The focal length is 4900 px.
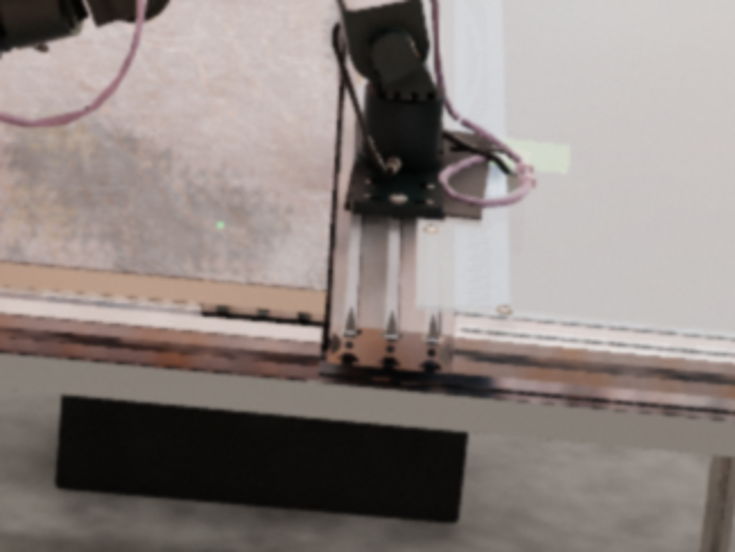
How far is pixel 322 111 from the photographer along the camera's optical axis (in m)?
3.93

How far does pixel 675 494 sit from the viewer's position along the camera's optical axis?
17.066 ft

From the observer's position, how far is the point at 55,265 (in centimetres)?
358.0

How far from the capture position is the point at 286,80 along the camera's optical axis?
13.089 feet

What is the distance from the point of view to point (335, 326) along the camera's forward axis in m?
3.54

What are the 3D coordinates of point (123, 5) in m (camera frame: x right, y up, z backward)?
(-0.184, 0.204, -3.701)

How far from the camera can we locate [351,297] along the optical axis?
360.5cm

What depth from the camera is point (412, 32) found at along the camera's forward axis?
147.73 inches

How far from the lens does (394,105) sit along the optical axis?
3777 millimetres

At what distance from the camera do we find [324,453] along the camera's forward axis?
16.561 feet
